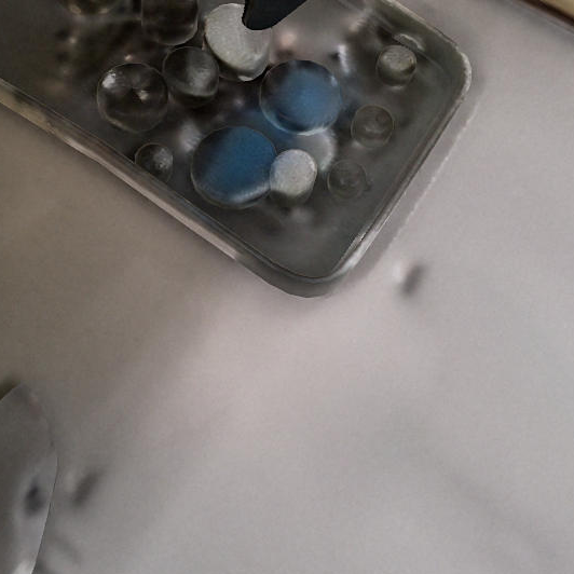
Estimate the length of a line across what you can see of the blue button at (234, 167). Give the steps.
Actual span ≈ 2.1 cm
Opposite edges: (234, 126), (234, 209)
Apparent span = 209 − 126 = 83 px
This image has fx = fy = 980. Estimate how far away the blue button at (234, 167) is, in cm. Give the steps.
Distance = focal length × actual span ÷ apparent span = 980 × 2.1 ÷ 83 = 24.8 cm
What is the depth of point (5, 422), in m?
0.20
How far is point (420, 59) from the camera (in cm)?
25.6
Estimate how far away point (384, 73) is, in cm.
24.9
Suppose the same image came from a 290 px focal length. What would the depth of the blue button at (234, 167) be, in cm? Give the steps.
Distance = focal length × actual span ÷ apparent span = 290 × 2.1 ÷ 83 = 7.3 cm
